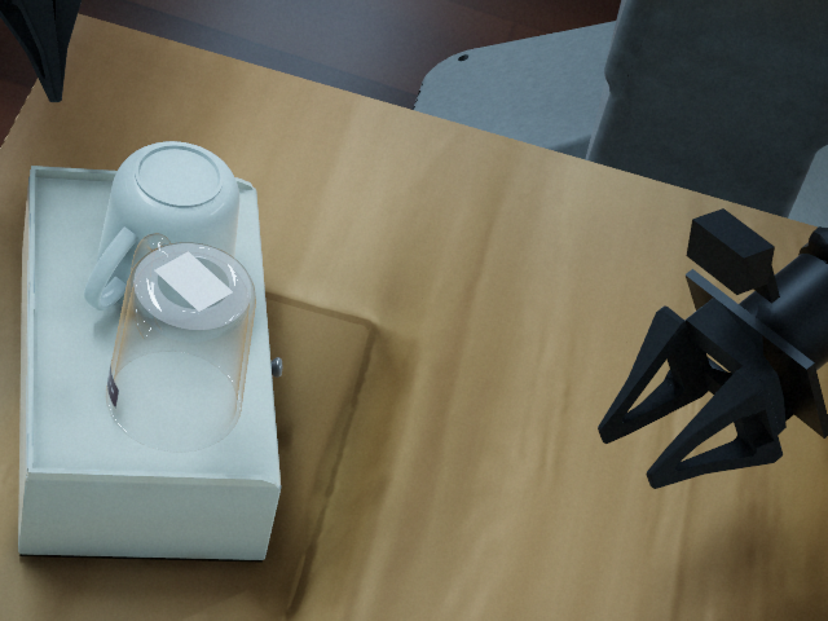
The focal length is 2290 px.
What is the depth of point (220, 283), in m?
1.21
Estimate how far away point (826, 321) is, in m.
1.27
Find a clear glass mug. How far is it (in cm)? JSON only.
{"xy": [196, 333], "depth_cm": 118.8}
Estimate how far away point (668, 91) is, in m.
1.74
